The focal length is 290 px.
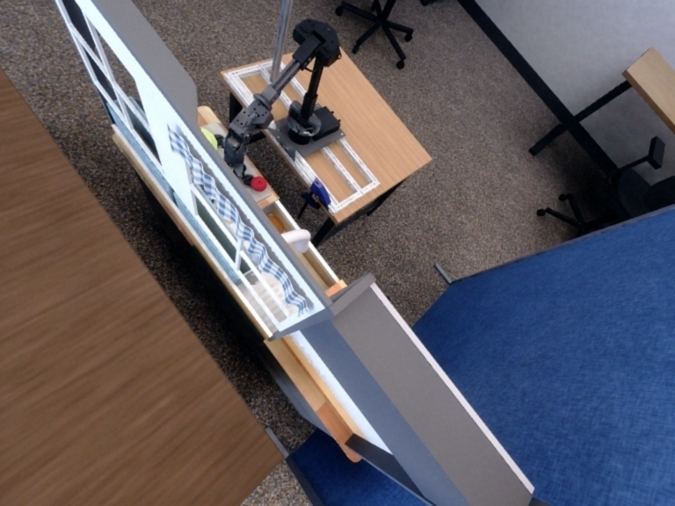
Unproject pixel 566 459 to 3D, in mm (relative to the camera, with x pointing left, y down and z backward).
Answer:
(-358, 322, -460)

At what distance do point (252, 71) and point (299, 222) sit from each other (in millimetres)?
688

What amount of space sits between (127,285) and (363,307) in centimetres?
49.8

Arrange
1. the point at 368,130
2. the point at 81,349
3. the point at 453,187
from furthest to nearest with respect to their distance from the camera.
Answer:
1. the point at 453,187
2. the point at 368,130
3. the point at 81,349

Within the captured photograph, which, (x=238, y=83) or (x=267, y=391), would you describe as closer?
(x=238, y=83)

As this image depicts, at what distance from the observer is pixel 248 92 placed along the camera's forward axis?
3.272 feet

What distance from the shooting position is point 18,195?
567mm

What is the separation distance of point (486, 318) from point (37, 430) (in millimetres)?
1159

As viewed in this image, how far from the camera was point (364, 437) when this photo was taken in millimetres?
701

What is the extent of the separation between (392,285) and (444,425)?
4.085ft

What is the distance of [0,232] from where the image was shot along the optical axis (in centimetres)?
53.9

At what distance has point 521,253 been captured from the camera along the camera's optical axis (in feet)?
6.619

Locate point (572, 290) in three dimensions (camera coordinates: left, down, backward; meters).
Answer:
(-0.671, 0.107, -0.838)

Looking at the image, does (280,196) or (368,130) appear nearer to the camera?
(368,130)

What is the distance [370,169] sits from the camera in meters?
1.092

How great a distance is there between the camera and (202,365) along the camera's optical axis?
1.900 ft

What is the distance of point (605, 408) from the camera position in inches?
19.17
